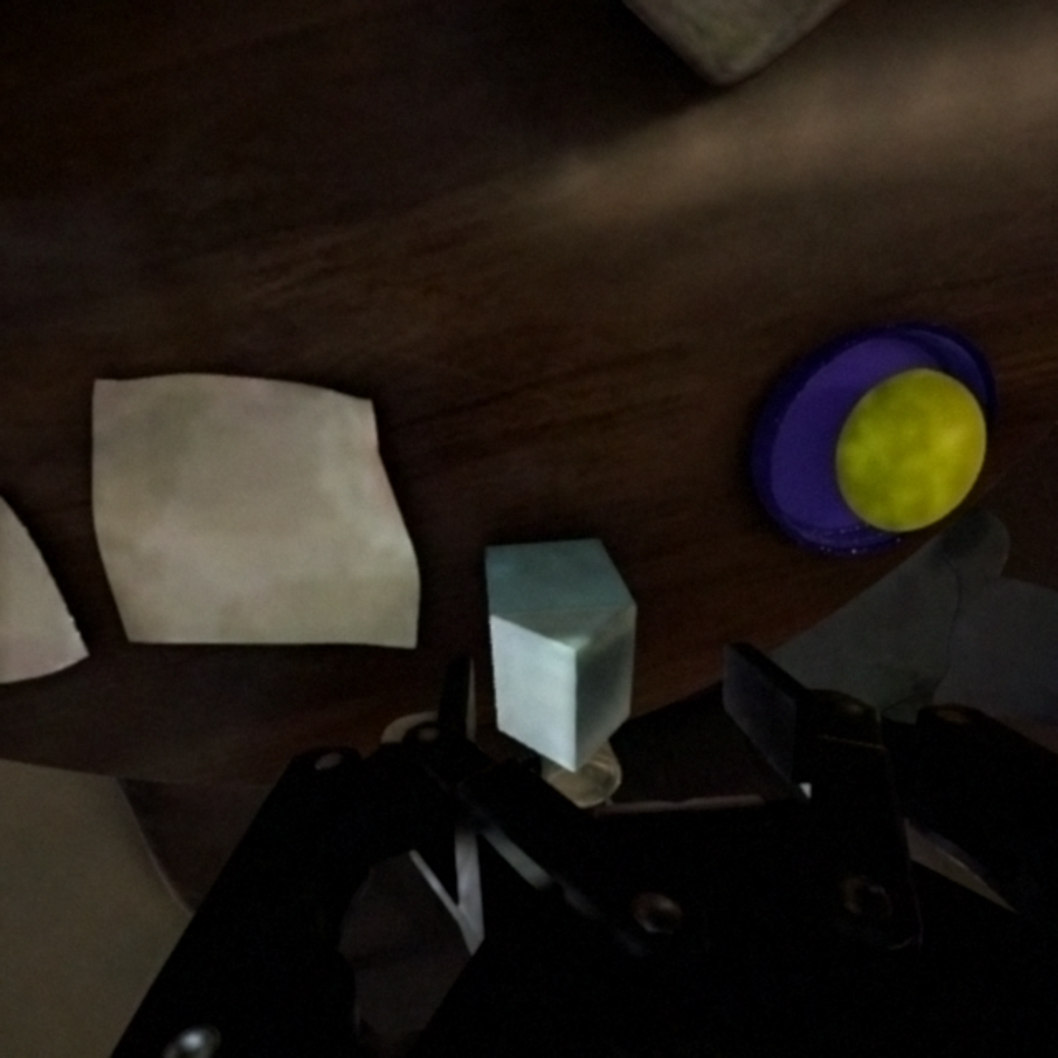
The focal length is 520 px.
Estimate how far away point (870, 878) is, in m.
0.065
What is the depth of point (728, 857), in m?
0.076
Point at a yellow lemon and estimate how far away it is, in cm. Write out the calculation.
Location: (901, 447)
Edges: (860, 400), (961, 500)
Apparent size = √((961 - 860)² + (500 - 400)²) = 142 px
Real size ≈ 4.9 cm
Depth = focal length · real size / apparent size = 520 · 4.9 / 142 = 17.9 cm
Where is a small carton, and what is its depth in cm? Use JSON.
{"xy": [579, 607], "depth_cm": 17.8}
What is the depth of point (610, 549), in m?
0.232
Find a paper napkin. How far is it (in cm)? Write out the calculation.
Location: (290, 549)
Edges: (92, 506), (399, 512)
Apparent size = √((399 - 92)² + (512 - 506)²) = 307 px
Real size ≈ 11.7 cm
Depth = focal length · real size / apparent size = 520 · 11.7 / 307 = 19.8 cm
